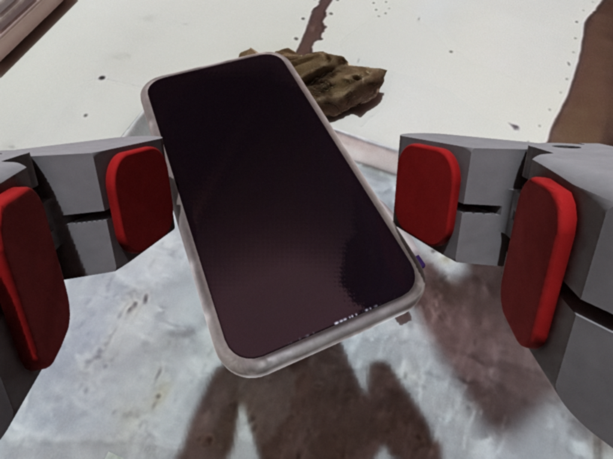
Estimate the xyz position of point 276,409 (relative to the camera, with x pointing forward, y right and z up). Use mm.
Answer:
(258, -21, -129)

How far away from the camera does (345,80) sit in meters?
0.36

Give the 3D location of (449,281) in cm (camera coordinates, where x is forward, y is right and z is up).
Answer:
(30.7, 12.3, -4.4)

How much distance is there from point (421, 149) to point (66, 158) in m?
0.10

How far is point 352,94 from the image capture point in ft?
1.21

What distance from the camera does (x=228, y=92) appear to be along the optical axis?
0.564 feet

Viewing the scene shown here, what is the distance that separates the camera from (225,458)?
24.3cm

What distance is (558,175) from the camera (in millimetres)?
63

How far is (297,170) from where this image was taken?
0.15m

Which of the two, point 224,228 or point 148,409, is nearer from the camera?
point 224,228

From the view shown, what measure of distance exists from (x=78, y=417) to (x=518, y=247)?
0.29 m

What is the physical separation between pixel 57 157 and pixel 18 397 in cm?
5.8

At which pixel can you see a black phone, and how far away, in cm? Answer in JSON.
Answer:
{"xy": [288, 253], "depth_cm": 13.0}

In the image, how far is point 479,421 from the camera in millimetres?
262

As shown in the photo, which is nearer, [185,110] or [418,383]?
[185,110]

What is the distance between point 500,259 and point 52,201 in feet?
0.41

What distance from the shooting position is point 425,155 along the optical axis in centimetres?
11.3

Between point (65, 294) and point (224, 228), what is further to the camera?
point (224, 228)
